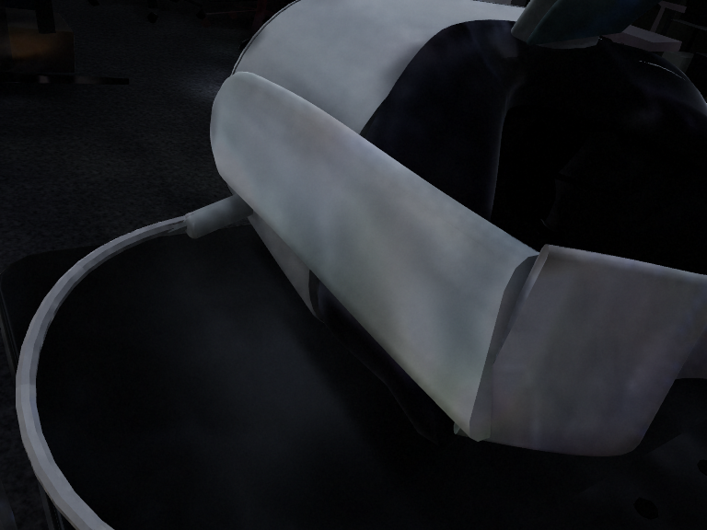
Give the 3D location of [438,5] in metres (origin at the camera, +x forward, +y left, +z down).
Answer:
(0.198, -0.027, -0.082)

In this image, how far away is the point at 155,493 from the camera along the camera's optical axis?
5.10 inches

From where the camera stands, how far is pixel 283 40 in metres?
0.174

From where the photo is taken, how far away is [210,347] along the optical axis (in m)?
0.169

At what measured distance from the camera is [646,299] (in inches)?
3.18

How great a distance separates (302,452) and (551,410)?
2.87 inches

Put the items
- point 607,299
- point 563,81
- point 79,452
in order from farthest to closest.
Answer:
1. point 563,81
2. point 79,452
3. point 607,299

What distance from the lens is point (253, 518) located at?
129 millimetres

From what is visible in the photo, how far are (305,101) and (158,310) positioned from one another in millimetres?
79

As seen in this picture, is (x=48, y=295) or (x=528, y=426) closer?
(x=528, y=426)

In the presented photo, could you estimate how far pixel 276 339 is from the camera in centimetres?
17.7

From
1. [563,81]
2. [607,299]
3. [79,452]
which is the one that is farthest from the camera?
[563,81]

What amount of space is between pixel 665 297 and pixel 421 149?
0.064 m

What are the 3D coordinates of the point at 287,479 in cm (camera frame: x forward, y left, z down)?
(13.8, 1.5, 4.8)

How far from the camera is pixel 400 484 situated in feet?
0.469

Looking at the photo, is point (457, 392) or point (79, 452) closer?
point (457, 392)

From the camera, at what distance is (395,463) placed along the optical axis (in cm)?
14.8

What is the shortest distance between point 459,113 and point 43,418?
0.115m

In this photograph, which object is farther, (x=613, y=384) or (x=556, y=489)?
(x=556, y=489)

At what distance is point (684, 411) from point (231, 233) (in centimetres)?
15.5

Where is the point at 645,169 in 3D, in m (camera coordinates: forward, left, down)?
(0.200, -0.094, -0.031)

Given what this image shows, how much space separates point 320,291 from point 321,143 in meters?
0.043

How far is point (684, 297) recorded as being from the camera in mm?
82
